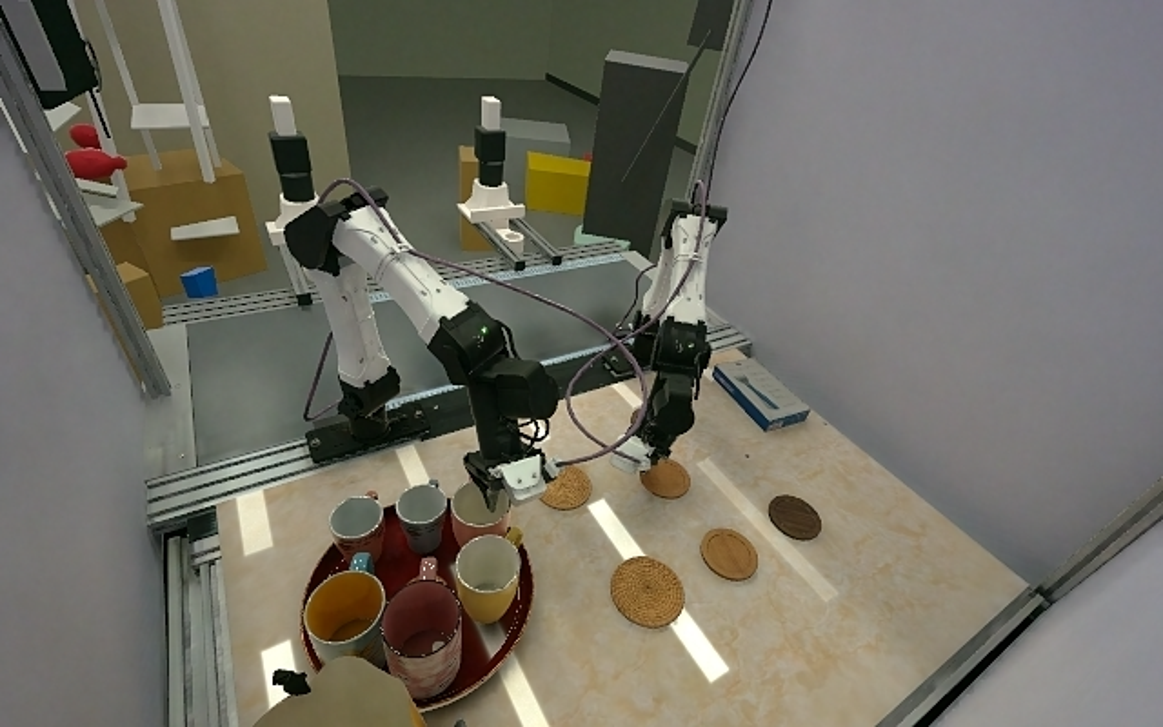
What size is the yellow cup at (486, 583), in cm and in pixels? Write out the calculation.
Real span ≈ 11.2 cm
Opposite edges: (484, 623), (490, 534)
Span in the image = √((490 - 484)² + (623 - 534)²) = 89 px
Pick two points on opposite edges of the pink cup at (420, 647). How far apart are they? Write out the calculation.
Real span ≈ 15.2 cm
Opposite edges: (420, 565), (420, 699)
Span in the image = 699 - 565 = 134 px
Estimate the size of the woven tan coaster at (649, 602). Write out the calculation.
Real span ≈ 10.9 cm
Opposite edges: (610, 580), (683, 604)
Span in the image = √((683 - 610)² + (604 - 580)²) = 77 px
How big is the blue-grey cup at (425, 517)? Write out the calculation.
Real span ≈ 9.9 cm
Opposite edges: (415, 485), (436, 548)
Span in the image = √((436 - 415)² + (548 - 485)²) = 66 px
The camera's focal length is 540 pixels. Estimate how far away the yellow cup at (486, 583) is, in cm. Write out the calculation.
Distance = focal length · real span / span in the image = 540 · 11.2 / 89 = 68.0 cm
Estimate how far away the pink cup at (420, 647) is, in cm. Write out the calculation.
Distance = focal length · real span / span in the image = 540 · 15.2 / 134 = 61.3 cm
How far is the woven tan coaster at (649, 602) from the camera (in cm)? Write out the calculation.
Distance = focal length · real span / span in the image = 540 · 10.9 / 77 = 76.4 cm
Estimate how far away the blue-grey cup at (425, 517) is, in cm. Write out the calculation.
Distance = focal length · real span / span in the image = 540 · 9.9 / 66 = 81.0 cm
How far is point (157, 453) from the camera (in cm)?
88.0
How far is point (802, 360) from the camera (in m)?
1.252
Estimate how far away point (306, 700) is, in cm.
43.5
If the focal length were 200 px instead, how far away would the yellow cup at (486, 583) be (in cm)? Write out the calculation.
Distance = focal length · real span / span in the image = 200 · 11.2 / 89 = 25.2 cm
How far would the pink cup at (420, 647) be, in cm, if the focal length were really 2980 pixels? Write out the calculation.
Distance = focal length · real span / span in the image = 2980 · 15.2 / 134 = 338.0 cm
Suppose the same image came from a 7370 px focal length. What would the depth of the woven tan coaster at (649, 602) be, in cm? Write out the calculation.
Distance = focal length · real span / span in the image = 7370 · 10.9 / 77 = 1043.3 cm
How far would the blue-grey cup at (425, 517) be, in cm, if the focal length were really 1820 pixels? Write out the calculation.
Distance = focal length · real span / span in the image = 1820 · 9.9 / 66 = 273.0 cm
